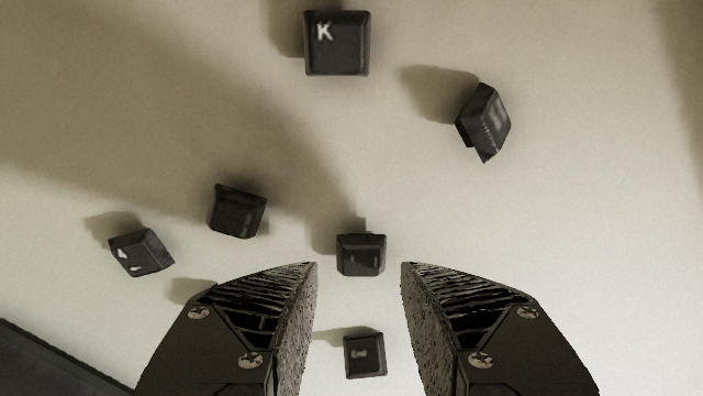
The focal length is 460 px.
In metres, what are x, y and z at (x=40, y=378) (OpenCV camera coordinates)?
(-0.130, 0.075, 0.192)

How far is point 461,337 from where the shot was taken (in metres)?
0.10

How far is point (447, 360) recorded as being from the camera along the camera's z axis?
0.10 metres

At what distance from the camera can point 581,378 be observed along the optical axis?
8.4 cm

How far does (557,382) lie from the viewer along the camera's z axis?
83 millimetres

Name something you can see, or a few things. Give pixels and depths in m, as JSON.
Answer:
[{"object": "black keycap", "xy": [138, 259], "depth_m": 0.163}]

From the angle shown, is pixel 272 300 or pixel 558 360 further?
pixel 272 300

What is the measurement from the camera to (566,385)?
3.24 inches

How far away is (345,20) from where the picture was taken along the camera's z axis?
0.389 feet

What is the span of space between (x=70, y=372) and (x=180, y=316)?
0.437ft

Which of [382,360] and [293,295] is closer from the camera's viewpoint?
[293,295]

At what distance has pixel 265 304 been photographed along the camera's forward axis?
11.4cm

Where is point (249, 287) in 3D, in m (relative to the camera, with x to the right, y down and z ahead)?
(-0.027, 0.024, 0.124)

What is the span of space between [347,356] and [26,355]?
0.13m

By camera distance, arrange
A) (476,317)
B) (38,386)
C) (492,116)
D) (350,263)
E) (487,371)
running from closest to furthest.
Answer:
1. (487,371)
2. (476,317)
3. (492,116)
4. (350,263)
5. (38,386)

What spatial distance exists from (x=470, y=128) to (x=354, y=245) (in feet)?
0.19

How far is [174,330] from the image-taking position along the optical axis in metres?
0.10

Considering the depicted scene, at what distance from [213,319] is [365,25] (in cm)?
8.1
